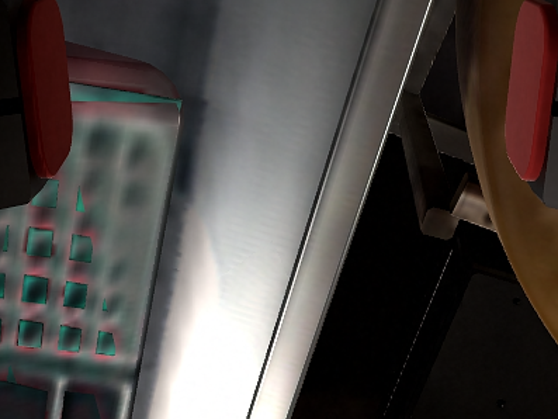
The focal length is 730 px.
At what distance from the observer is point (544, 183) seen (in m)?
0.135

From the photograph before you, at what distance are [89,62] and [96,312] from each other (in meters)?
0.112

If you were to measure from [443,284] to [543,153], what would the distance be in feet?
2.925

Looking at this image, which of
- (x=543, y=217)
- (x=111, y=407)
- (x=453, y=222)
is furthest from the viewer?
(x=453, y=222)

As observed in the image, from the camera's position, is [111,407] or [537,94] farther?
[111,407]

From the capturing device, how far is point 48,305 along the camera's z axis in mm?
311

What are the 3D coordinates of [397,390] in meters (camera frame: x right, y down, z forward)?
(0.175, 0.268, 1.083)

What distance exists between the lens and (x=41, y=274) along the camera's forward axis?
11.92 inches

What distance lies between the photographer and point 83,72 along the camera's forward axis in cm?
27.3

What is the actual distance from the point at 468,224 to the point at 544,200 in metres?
0.838

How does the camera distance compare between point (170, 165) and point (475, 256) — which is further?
point (475, 256)

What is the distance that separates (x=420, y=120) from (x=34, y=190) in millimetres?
677

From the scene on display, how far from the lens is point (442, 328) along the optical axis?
2.996 feet

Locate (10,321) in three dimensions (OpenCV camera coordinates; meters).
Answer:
(-0.111, 0.046, 0.308)

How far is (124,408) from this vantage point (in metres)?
0.357

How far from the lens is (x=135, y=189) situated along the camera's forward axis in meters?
0.301

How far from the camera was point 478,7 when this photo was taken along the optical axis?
0.374m

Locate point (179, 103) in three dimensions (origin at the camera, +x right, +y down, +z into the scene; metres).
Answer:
(-0.040, -0.042, 0.291)

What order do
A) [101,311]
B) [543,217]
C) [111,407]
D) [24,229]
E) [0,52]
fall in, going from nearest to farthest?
[0,52] < [24,229] < [101,311] < [111,407] < [543,217]

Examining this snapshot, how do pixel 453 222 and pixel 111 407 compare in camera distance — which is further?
pixel 453 222

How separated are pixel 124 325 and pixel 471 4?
0.249 meters

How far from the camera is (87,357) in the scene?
0.333m

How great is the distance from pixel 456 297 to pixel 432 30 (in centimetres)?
32.0
